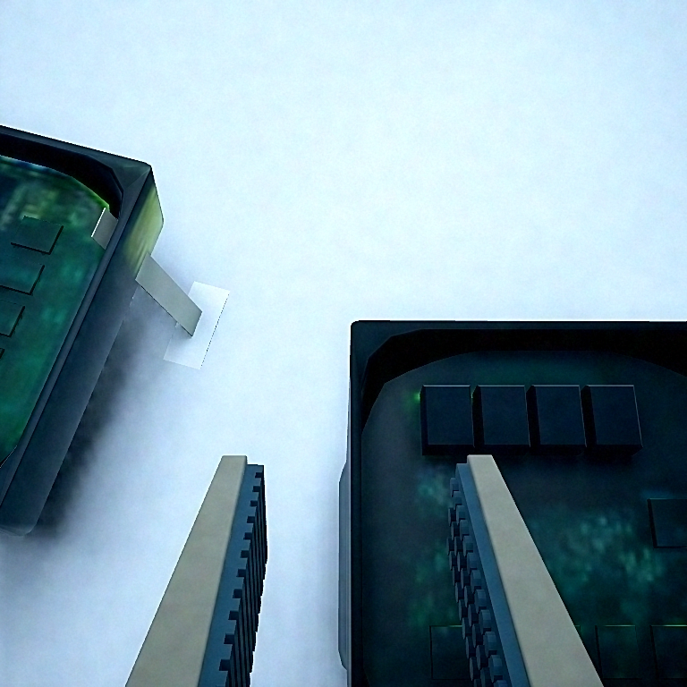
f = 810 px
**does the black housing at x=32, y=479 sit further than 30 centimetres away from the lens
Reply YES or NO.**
NO

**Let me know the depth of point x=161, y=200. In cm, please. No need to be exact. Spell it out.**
twenty-four centimetres

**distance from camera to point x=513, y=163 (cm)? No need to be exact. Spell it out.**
twenty-five centimetres

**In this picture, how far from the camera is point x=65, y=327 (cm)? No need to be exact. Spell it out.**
eighteen centimetres

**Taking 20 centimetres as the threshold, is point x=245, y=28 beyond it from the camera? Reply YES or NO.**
YES

